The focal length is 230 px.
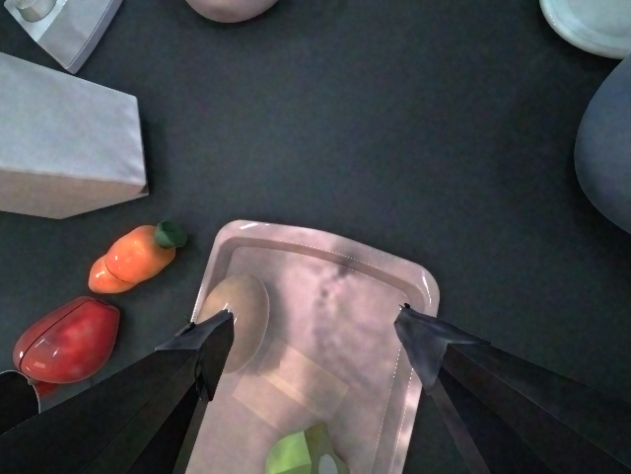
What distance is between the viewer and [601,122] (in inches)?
4.63

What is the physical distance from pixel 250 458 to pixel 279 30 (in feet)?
1.03

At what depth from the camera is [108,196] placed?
0.537 feet

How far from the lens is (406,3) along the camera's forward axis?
175 millimetres

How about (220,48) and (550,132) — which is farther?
(220,48)

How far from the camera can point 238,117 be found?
181 millimetres

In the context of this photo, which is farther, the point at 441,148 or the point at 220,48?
the point at 220,48

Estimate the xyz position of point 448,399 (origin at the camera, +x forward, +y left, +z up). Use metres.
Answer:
(0.075, -0.039, -0.049)

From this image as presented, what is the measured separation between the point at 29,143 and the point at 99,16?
0.550ft

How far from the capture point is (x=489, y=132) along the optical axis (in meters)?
0.16

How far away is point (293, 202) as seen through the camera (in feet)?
0.56

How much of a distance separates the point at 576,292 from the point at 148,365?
0.21 meters

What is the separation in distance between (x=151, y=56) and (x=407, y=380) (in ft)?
1.05

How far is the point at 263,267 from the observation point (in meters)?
0.17

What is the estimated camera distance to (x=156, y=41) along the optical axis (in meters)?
0.20

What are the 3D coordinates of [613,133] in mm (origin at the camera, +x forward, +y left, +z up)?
(112, -125, 44)
